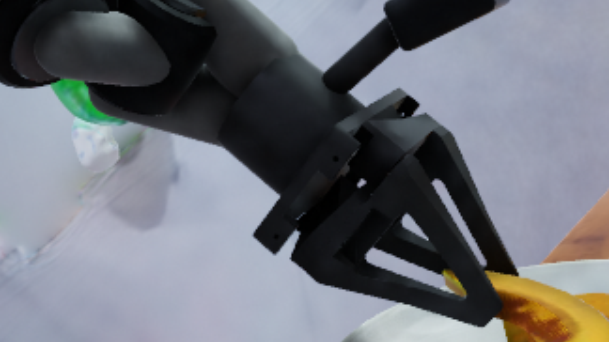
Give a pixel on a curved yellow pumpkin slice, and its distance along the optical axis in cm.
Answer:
[598, 341], 39.2 cm

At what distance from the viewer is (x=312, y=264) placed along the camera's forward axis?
0.420m

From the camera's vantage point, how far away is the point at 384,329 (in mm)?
493

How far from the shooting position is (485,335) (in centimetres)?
49.3

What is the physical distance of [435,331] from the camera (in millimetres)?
500

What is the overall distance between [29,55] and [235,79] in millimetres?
96

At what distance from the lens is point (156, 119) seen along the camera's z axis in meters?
0.445

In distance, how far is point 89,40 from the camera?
1.244ft

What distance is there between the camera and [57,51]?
37.5 centimetres

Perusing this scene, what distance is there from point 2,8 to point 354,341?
233 millimetres

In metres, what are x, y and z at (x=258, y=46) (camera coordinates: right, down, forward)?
(-0.021, -0.055, 0.431)

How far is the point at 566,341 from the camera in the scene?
15.45 inches

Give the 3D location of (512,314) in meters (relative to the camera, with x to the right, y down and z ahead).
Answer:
(0.089, 0.062, 0.419)
